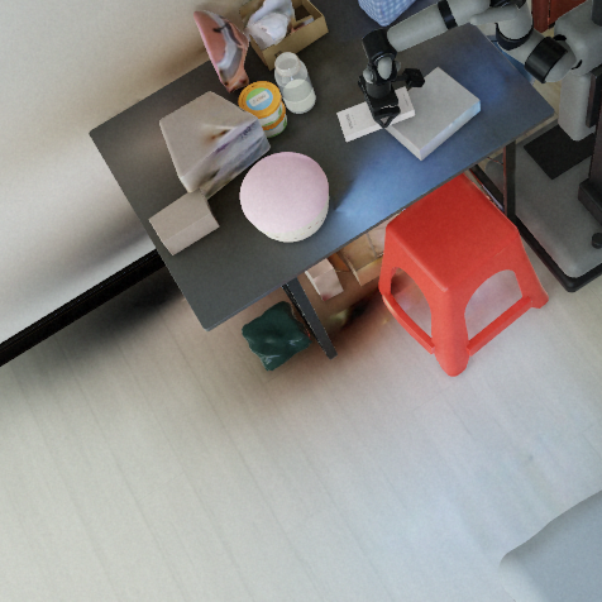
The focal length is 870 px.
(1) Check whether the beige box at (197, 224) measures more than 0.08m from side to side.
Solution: yes
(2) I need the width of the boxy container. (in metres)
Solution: approximately 0.23m
